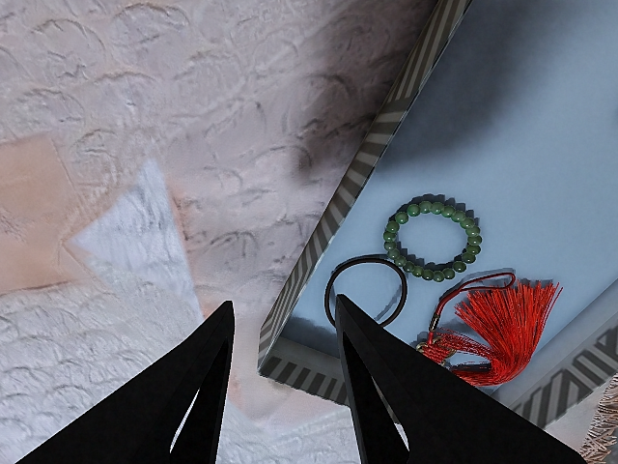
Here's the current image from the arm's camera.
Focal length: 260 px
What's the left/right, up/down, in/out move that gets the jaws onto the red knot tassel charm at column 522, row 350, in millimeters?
right by 179, down by 87, forward by 47

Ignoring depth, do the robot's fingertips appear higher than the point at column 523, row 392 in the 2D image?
yes

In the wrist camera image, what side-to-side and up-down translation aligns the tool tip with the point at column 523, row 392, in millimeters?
right by 201, down by 139

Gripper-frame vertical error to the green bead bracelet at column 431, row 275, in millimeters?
down by 29

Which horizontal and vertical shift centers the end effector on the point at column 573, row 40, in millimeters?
right by 154, up by 107

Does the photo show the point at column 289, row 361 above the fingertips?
no

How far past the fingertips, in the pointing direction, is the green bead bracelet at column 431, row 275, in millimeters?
60

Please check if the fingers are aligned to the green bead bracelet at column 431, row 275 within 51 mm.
no

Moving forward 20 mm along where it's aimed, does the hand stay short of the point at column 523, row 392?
yes

